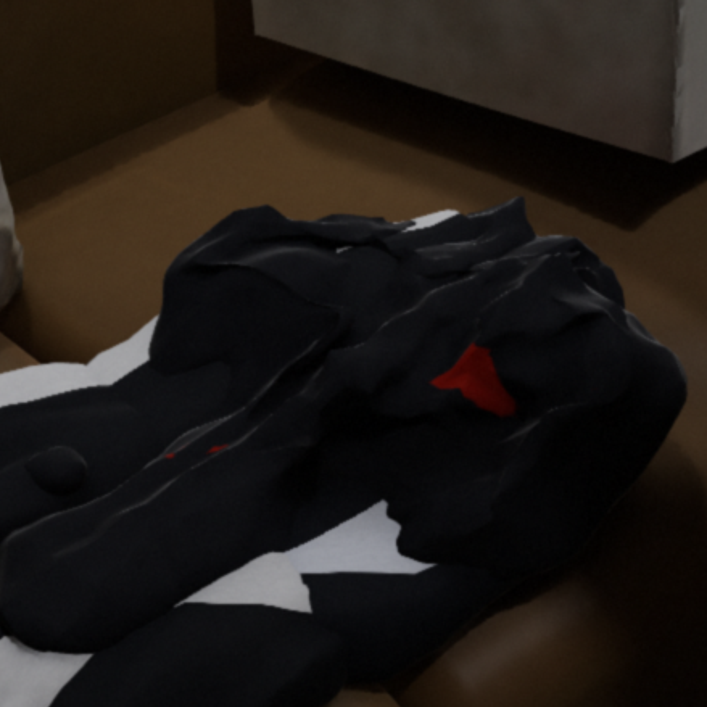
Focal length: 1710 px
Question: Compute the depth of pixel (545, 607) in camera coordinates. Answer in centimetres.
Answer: It's about 72.3 centimetres away.

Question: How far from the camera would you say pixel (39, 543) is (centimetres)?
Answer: It's about 68.0 centimetres away.

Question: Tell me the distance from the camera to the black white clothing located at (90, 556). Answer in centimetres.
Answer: Looks like 66.6 centimetres.

